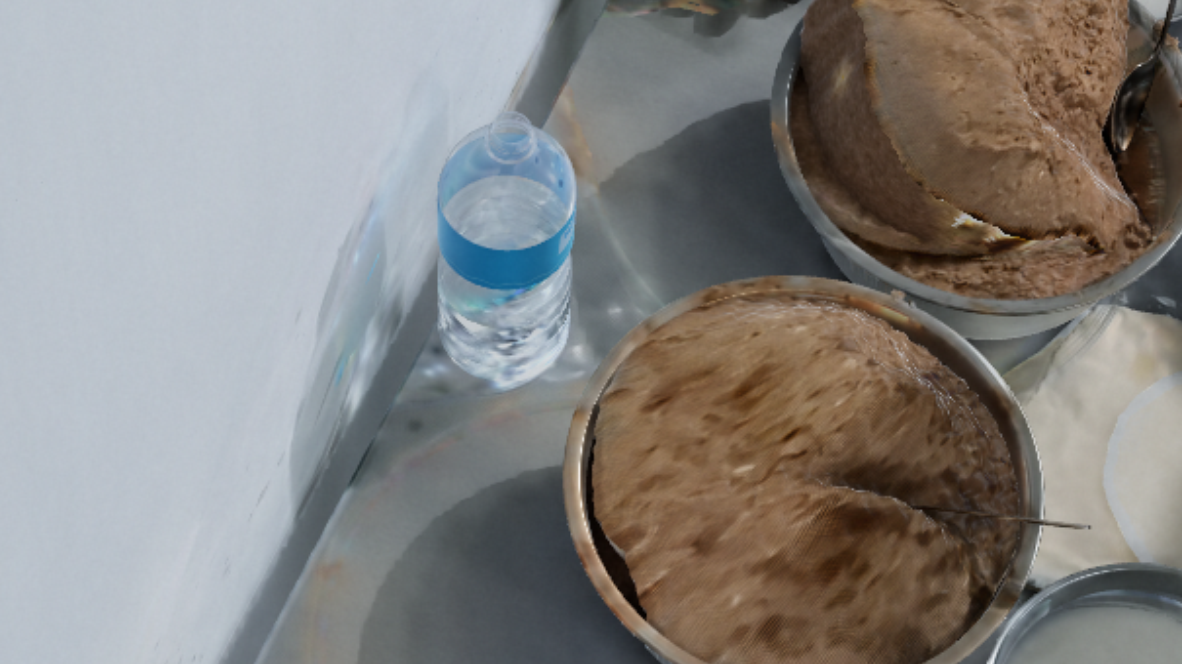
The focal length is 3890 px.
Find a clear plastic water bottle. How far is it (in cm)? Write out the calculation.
Location: (506, 207)
Edge pixels: (440, 247), (572, 247)
Size in the image = 572 − 440 = 132 px
Actual size ≈ 8.6 cm
Distance from the camera = focal length × actual size / size in the image = 3890 × 8.6 / 132 = 253.4 cm
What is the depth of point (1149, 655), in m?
2.55
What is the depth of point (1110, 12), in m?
2.65
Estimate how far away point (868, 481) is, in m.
2.48
